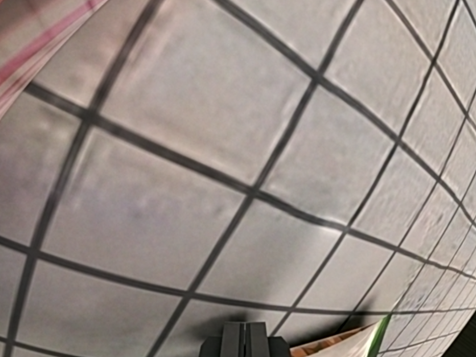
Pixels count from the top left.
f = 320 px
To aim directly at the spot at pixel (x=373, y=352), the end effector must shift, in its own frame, down.
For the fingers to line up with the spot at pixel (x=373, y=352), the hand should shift 7 cm right.
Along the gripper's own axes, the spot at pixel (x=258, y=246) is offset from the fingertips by 0 cm right, 4 cm up and 1 cm forward.
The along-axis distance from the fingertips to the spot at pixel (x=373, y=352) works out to 5 cm.
